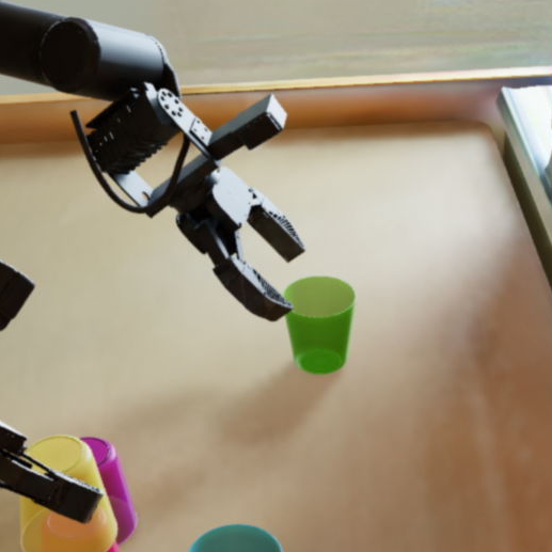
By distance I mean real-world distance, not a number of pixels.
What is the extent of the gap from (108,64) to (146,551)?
0.465 meters

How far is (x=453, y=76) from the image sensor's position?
1.911 metres

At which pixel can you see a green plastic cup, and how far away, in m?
[316,337], 1.407 m

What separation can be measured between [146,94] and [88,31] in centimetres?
8.3

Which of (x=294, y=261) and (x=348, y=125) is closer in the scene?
(x=294, y=261)

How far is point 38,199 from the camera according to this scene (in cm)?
179.3

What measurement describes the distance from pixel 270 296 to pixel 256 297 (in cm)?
1.6

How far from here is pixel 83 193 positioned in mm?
1800

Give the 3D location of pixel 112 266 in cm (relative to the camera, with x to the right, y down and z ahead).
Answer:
(-19.7, -1.2, 164.6)

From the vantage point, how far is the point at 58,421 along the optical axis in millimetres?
1400

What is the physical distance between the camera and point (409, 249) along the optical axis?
1.652 m

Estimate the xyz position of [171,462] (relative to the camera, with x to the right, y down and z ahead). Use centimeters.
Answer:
(-10.2, 18.3, 133.8)

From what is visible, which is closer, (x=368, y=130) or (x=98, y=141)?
(x=98, y=141)

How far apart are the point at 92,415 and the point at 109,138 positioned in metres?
0.288

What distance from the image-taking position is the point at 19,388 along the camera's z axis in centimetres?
145.0

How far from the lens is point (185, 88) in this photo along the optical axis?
1.914 meters

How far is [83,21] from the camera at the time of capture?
132.0 centimetres

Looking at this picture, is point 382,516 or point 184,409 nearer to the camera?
point 382,516
